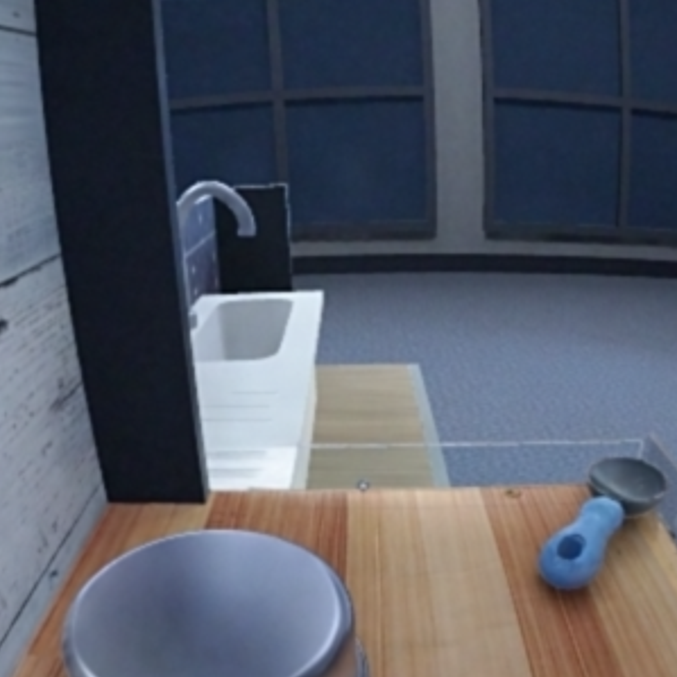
Report the depth value at the blue-handled utensil at <626, 492>.

10.7 inches

Tell me the distance from the viewpoint to the silver metal pot at <198, 630>.

6.4 inches

From where the camera sits, does the surface at <623, 605> lie nearer than the surface at <499, 512>? True or false?

true

From the camera, how far is the surface at <612, 626>?

7.8 inches

Estimate the distance between the camera and the surface at <263, 506>.

11.0 inches

How far is the surface at <499, 512> to the blue-handled utensil at <626, 492>?

2.4 inches

Work out how far the surface at <503, 506> is from the camera's viewpoint.

10.8 inches

what is distance between the surface at <263, 506> and the silver metal pot at <198, 630>

4.6 inches

